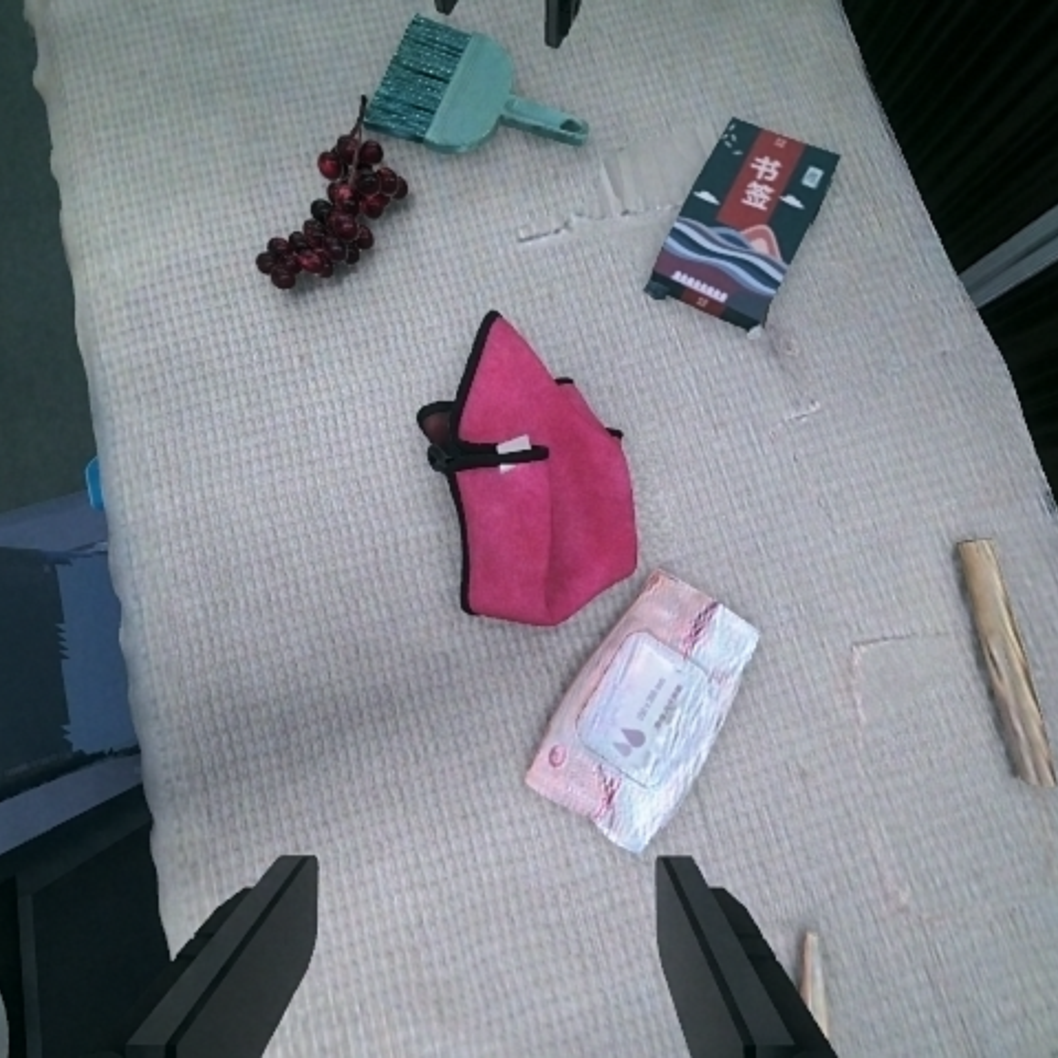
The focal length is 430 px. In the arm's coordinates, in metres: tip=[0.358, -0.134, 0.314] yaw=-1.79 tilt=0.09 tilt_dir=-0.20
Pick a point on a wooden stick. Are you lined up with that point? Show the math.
Wooden stick: pixel (999, 609)
Spot straight below the gripper: (515, 674)
Gap right in the picture ≈ 0.343 m
Gap up in the picture ≈ 0.049 m
Picture right, in the arm's axes = (cos(yaw), sin(yaw)) = (cos(-1.79), sin(-1.79)) = (-0.217, -0.976)
Picture up, in the arm's axes = (-sin(yaw), cos(yaw)) = (0.976, -0.217)
Move = gap right × picture right + gap up × picture up = 0.343 × (-0.217, -0.976) + 0.049 × (0.976, -0.217) = (-0.027, -0.345) m
Goal = tip + move = (0.358, -0.134) + (-0.027, -0.345) = (0.331, -0.479) m
Distance to move = √((-0.027)² + (-0.345)²) = 0.346 m
Lined up (within 0.02 m)? 0.346 ≥ 0.02, so no
